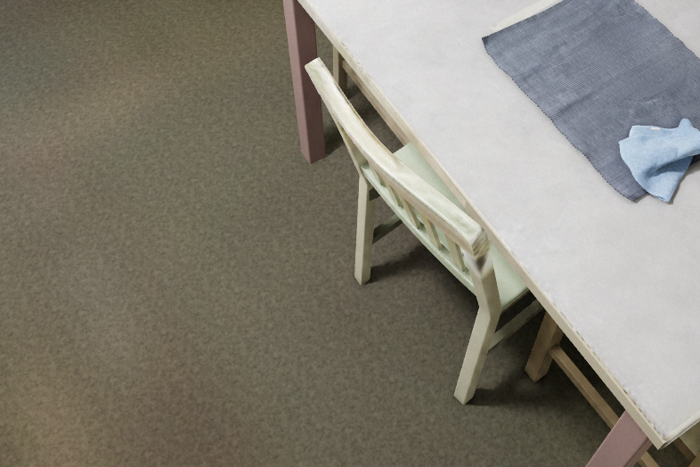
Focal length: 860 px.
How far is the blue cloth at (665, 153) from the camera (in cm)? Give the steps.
Actual size ~ 11.6 cm
Opposite edges: (630, 129), (687, 169)
Apparent size = sqrt((687 - 630)**2 + (169 - 129)**2) = 70 px
Depth = focal length * actual size / apparent size = 860 * 11.6 / 70 = 142.5 cm
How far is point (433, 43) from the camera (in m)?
1.651
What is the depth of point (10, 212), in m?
2.292
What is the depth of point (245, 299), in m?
2.144
